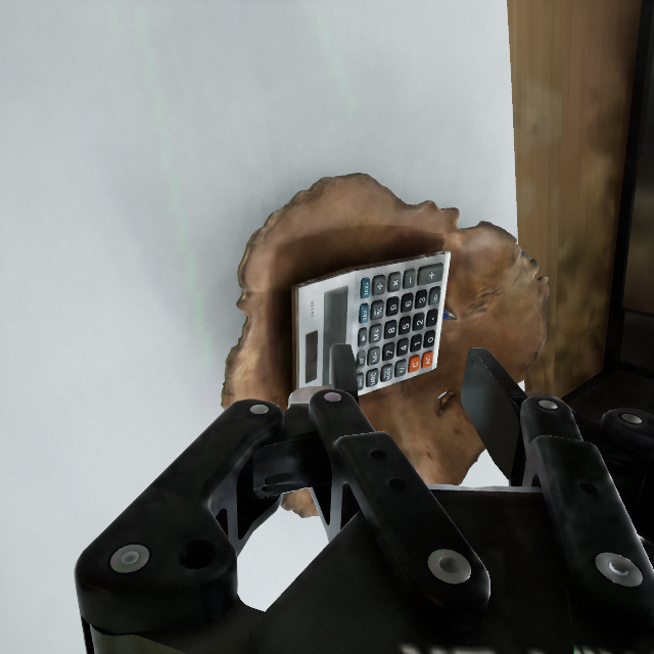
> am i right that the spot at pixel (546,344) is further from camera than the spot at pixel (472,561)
Yes.
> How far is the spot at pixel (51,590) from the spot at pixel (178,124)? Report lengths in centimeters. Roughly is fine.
29 cm.
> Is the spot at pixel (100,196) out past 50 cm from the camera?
No.
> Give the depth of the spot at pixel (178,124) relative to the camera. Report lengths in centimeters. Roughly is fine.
28 cm.
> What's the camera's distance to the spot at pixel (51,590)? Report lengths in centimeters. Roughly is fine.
30 cm.
